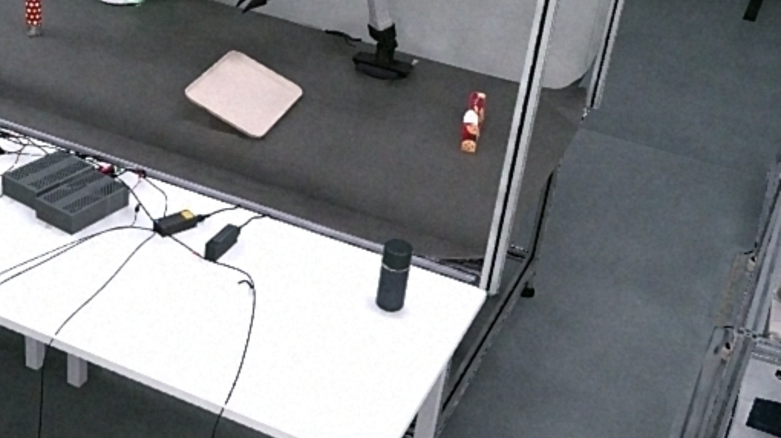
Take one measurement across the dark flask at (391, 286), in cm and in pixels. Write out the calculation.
Physical size: about 17.3 cm
Opposite edges: (388, 312), (399, 239)
Apparent size = sqrt((399 - 388)^2 + (312 - 239)^2) = 74 px
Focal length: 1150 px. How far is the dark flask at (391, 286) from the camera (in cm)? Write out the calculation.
Distance from the camera = focal length * physical size / apparent size = 1150 * 17.3 / 74 = 268.9 cm
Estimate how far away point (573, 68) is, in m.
3.698
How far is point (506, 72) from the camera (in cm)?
381.7
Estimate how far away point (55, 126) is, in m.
3.264
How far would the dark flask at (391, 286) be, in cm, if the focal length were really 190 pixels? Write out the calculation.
Distance from the camera = focal length * physical size / apparent size = 190 * 17.3 / 74 = 44.4 cm
